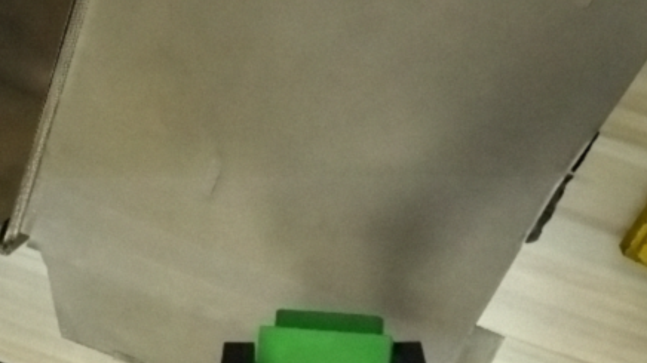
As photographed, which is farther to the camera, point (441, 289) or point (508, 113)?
point (441, 289)

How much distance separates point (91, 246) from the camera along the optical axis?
22.9cm

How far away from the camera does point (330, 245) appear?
0.742 feet

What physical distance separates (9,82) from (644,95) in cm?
24.7

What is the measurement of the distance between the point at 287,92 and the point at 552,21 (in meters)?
0.068

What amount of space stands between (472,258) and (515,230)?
1.5 cm

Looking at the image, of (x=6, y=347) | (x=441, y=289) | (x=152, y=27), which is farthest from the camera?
(x=6, y=347)

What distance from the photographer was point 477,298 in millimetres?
234

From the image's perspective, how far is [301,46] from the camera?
0.203m

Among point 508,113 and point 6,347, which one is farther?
point 6,347

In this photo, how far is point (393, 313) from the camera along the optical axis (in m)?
0.237

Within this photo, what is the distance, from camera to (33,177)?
219 mm

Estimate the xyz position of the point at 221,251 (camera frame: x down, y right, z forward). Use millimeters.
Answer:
(20, -30, 229)

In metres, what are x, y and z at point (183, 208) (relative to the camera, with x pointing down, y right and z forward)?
(0.008, -0.040, 0.223)

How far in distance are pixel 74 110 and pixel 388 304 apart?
0.105 m

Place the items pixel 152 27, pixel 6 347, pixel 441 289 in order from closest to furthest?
pixel 152 27
pixel 441 289
pixel 6 347

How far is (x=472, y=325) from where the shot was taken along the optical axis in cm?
23.9

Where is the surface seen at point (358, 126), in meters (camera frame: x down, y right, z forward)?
(-0.014, 0.009, 0.211)

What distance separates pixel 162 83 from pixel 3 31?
0.469 feet

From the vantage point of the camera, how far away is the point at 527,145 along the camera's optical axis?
0.212 metres

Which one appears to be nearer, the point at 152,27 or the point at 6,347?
the point at 152,27

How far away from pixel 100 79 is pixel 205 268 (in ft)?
0.203

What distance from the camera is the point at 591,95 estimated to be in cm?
20.5
